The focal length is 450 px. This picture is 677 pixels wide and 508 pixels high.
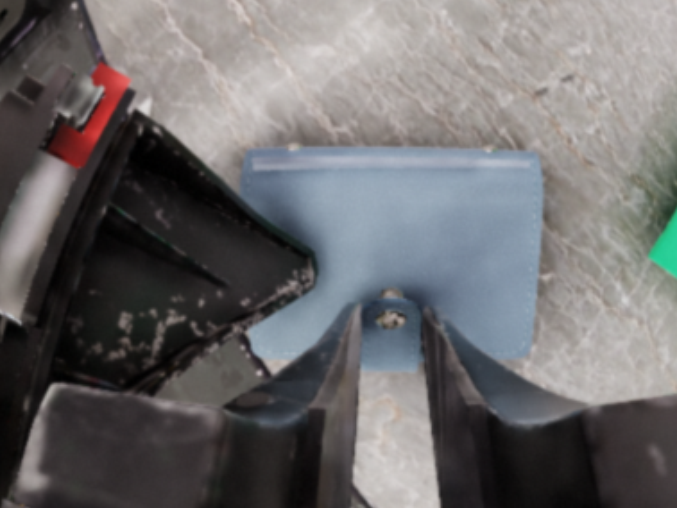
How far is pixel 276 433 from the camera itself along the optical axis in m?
0.051

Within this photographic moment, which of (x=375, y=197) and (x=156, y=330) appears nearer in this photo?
(x=156, y=330)

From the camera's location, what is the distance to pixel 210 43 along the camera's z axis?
163 millimetres

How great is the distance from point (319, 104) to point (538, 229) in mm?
93

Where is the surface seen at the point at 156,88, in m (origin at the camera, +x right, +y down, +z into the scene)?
(-0.078, -0.067, 0.170)

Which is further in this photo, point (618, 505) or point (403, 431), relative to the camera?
point (403, 431)

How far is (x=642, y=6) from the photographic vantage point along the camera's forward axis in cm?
13.7

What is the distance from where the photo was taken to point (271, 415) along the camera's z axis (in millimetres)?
65

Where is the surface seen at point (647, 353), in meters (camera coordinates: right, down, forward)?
(0.143, 0.050, 0.172)

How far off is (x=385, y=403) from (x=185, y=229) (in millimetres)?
121

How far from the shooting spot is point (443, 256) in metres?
0.150

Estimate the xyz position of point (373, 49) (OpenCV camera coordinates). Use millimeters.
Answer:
(12, -77, 157)

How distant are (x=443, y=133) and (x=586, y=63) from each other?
2.63 inches

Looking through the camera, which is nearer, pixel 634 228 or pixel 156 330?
pixel 156 330

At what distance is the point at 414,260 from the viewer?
0.151 meters

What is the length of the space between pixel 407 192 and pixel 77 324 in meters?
0.106

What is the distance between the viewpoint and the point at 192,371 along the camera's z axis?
19.6 centimetres

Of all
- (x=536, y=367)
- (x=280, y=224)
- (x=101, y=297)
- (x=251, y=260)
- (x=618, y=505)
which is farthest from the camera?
(x=536, y=367)

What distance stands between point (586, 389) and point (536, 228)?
0.093 m

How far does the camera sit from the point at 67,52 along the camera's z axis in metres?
0.169

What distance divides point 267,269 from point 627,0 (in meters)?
0.178

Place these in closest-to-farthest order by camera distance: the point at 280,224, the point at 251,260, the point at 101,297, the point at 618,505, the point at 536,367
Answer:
1. the point at 618,505
2. the point at 101,297
3. the point at 251,260
4. the point at 280,224
5. the point at 536,367

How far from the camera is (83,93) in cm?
6.9
